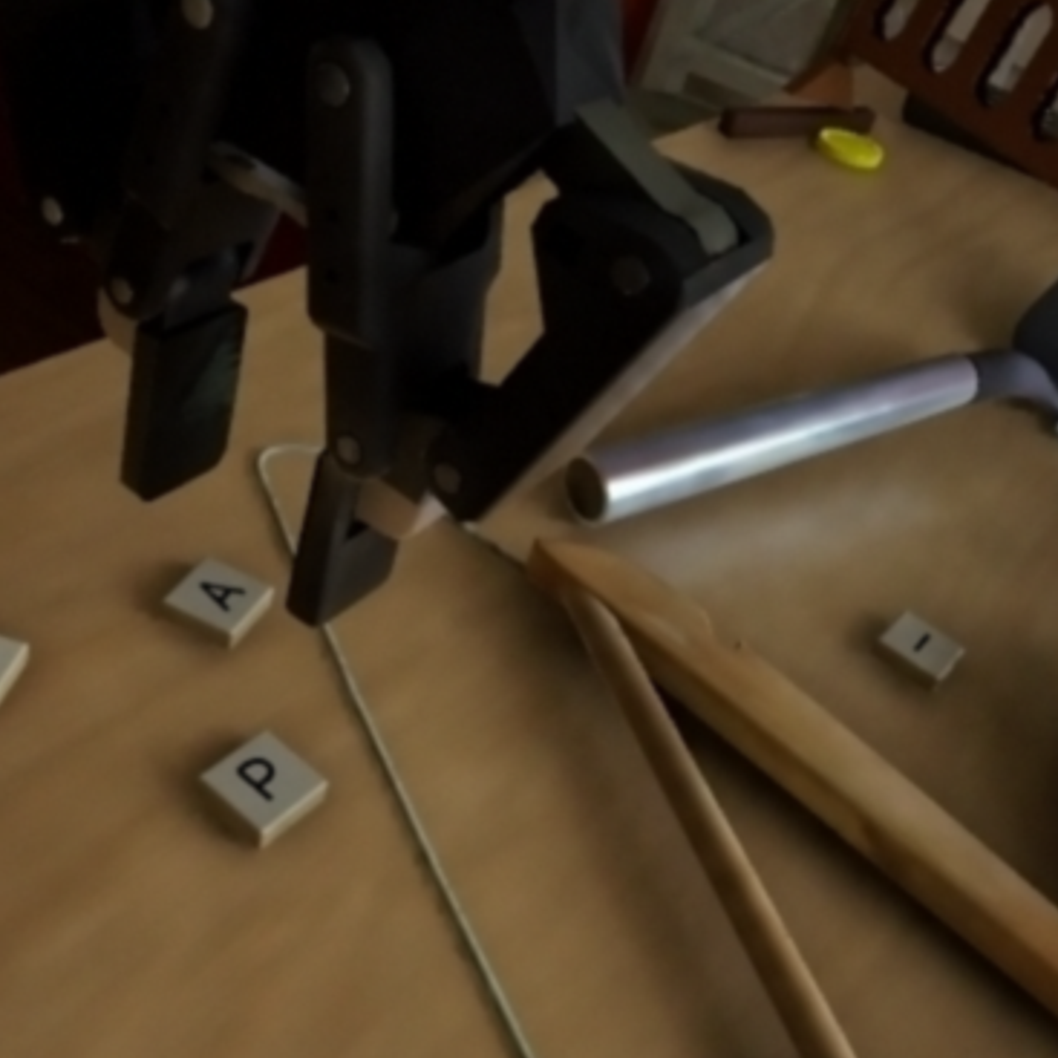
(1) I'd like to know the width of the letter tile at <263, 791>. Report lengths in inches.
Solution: 0.8 inches
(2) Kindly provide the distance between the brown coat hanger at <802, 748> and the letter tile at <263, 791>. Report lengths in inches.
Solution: 4.7 inches
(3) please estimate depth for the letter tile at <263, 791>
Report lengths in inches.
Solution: 10.6 inches
